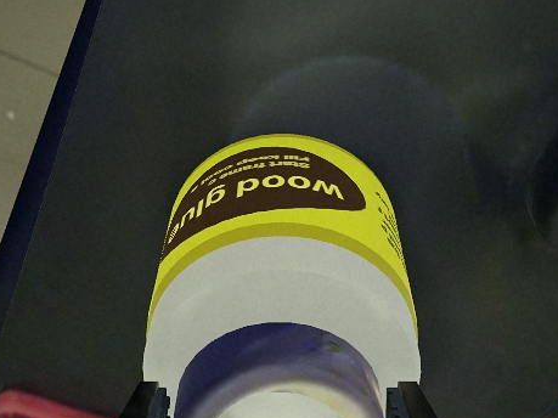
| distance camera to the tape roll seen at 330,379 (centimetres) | 20.0 |
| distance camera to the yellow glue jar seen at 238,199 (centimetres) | 23.8 |
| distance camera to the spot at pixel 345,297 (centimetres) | 21.3 |
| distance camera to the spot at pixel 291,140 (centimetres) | 26.7 |
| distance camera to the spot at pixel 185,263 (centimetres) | 22.6 |
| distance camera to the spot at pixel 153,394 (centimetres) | 20.1 |
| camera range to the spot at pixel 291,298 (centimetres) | 21.4 |
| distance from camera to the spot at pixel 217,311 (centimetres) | 21.6 |
